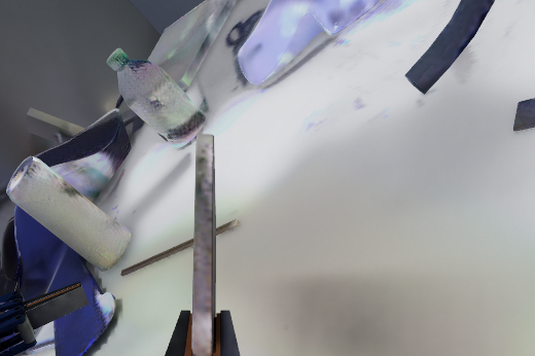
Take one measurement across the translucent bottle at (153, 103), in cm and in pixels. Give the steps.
Real span ≈ 8.0 cm
Edge pixels: (140, 118), (175, 82)
Span in the image = √((175 − 140)² + (118 − 82)²) = 50 px
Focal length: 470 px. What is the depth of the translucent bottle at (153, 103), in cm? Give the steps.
Depth = focal length × real span / span in the image = 470 × 8.0 / 50 = 75.2 cm
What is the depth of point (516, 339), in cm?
27.7
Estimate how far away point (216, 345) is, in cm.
19.3
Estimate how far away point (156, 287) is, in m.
0.586
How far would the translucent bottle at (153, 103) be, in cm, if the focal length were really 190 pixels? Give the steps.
Depth = focal length × real span / span in the image = 190 × 8.0 / 50 = 30.4 cm
